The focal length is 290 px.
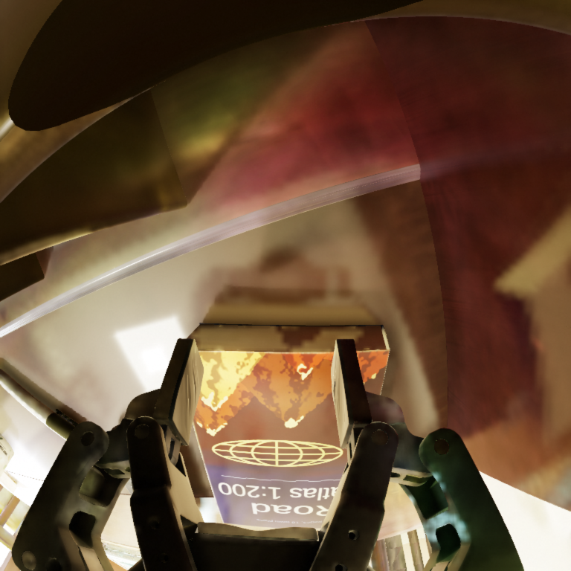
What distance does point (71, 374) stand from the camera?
0.596 ft

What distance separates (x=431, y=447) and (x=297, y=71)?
16.1cm

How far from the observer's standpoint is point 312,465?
162mm

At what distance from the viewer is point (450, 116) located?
83mm

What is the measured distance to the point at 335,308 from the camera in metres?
0.159

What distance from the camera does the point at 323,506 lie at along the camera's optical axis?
179 mm

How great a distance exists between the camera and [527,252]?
0.226 ft

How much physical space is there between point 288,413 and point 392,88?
17.8cm

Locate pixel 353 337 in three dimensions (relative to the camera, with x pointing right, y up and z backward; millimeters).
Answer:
(36, -27, -148)

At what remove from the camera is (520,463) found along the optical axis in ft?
0.275

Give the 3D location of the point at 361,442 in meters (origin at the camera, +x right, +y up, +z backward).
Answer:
(0.021, -0.044, -0.071)

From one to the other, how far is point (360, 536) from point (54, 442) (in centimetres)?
34.3

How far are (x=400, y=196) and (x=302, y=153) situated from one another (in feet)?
0.181

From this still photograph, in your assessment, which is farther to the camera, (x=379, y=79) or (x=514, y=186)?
(x=379, y=79)

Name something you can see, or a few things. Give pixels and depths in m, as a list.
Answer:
- marker (28, 399): 0.181 m

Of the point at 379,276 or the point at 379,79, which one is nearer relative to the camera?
the point at 379,79

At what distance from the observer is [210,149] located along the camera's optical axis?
12.7cm

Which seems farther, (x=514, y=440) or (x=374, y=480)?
(x=514, y=440)
